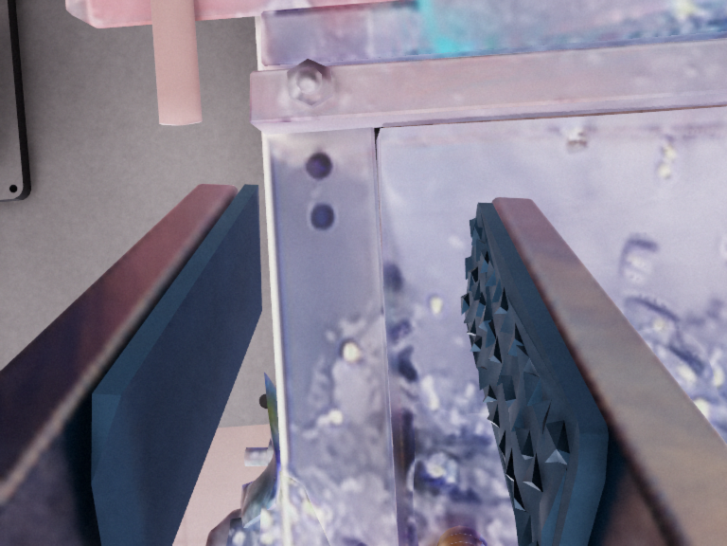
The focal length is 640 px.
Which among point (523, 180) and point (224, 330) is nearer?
point (224, 330)

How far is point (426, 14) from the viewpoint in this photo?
0.210 meters

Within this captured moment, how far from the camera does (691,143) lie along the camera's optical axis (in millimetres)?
220

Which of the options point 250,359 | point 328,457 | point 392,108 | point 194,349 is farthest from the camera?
point 250,359

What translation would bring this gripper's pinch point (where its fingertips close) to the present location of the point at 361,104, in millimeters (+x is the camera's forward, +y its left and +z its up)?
(109, 1, 51)

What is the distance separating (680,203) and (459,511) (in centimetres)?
13.5

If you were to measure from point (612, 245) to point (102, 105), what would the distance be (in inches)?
17.23

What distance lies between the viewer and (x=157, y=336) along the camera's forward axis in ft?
0.167

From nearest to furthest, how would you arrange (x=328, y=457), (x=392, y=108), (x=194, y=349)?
1. (x=194, y=349)
2. (x=392, y=108)
3. (x=328, y=457)

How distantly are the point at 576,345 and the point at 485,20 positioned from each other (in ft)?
0.595

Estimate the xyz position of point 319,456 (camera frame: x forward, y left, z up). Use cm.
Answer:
(22.7, 1.6, -6.5)

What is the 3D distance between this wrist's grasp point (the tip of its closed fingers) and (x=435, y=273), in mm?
141

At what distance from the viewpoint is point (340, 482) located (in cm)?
22.6

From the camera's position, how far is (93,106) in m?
0.522

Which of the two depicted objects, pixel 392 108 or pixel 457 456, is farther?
pixel 457 456

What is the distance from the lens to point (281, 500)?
0.749 ft

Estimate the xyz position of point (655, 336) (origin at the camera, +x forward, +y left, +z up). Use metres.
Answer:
(0.232, -0.106, -0.023)

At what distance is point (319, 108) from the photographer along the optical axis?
20.4cm

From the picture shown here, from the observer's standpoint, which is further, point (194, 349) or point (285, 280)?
point (285, 280)

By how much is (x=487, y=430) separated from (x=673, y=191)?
108 millimetres

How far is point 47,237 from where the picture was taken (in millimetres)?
524

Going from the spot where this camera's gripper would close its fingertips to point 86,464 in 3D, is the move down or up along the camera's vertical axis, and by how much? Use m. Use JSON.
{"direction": "down", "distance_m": 0.016}

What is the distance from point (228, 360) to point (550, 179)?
0.566 feet

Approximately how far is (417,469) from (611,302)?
0.188 m

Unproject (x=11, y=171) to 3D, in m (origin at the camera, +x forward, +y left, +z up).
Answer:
(0.513, 0.281, 0.081)

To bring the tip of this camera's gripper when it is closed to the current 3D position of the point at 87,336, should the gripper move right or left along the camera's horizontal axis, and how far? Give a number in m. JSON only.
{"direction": "left", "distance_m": 0.022}

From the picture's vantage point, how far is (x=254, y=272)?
0.298ft
